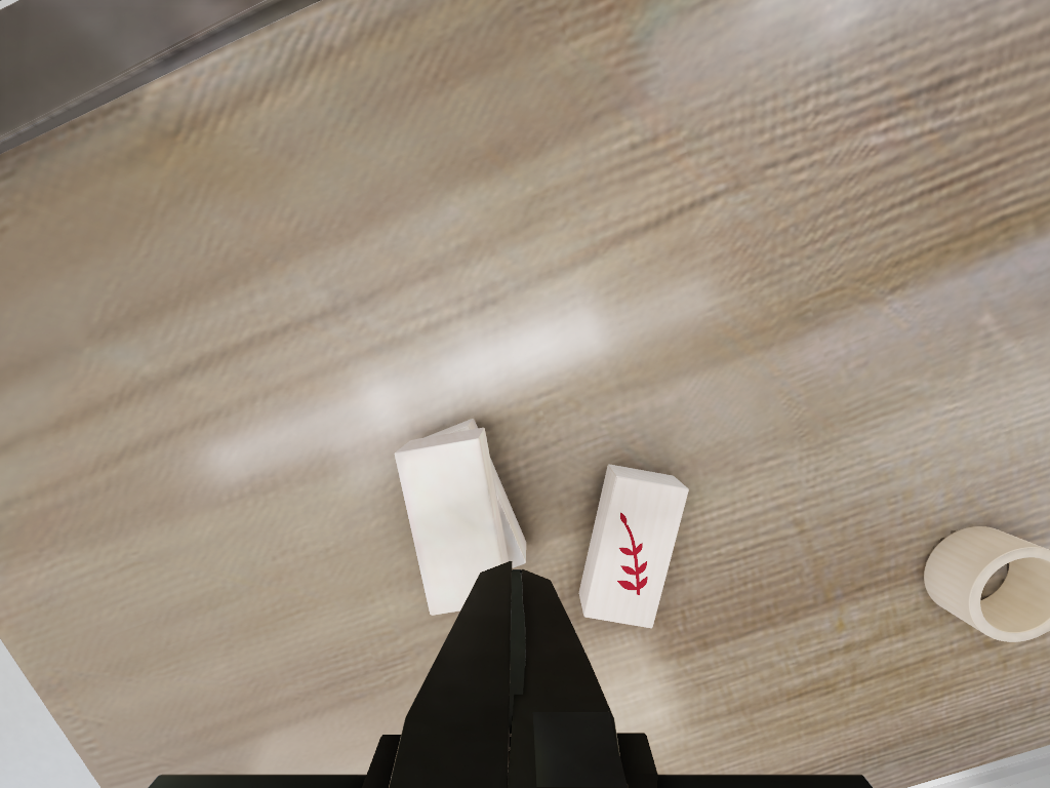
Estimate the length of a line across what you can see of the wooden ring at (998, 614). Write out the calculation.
Actual span ~ 4.0 cm
Edges: (975, 627), (1011, 534)
Apparent span = sqrt((1011 - 975)**2 + (627 - 534)**2) = 100 px
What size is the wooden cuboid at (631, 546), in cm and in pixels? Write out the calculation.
Actual span ~ 6.2 cm
Edges: (615, 621), (649, 472)
Apparent span = sqrt((649 - 615)**2 + (621 - 472)**2) = 153 px
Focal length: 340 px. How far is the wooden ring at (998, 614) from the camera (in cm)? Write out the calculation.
Depth = focal length * actual span / apparent span = 340 * 4.0 / 100 = 13.6 cm
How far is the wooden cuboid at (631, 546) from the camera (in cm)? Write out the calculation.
Depth = focal length * actual span / apparent span = 340 * 6.2 / 153 = 13.8 cm
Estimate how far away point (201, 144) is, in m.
0.127
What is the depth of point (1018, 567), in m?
0.145
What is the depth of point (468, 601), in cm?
7.1
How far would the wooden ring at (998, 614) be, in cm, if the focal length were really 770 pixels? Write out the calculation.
Depth = focal length * actual span / apparent span = 770 * 4.0 / 100 = 30.8 cm
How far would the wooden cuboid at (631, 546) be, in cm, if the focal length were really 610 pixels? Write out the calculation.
Depth = focal length * actual span / apparent span = 610 * 6.2 / 153 = 24.7 cm
